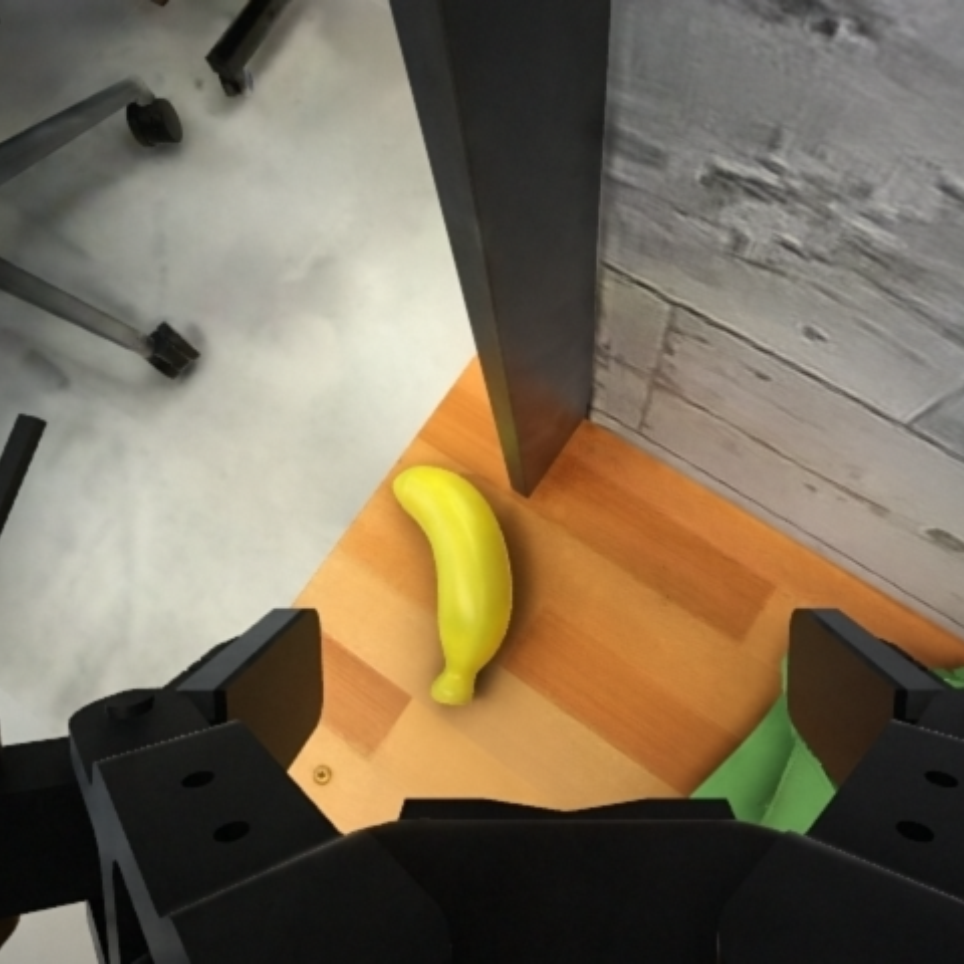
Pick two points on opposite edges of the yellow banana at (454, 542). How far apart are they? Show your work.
Actual size ≈ 8.0 cm
Opposite edges: (440, 468), (478, 670)
Apparent size = √((478 - 440)² + (670 - 468)²) = 206 px
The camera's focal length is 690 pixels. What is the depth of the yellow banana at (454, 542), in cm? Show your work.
Distance = focal length × actual size / apparent size = 690 × 8.0 / 206 = 26.8 cm
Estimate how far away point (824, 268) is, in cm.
14.3
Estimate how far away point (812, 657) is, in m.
0.115
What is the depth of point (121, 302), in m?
0.994
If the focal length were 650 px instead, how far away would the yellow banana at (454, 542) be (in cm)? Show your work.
Distance = focal length × actual size / apparent size = 650 × 8.0 / 206 = 25.2 cm
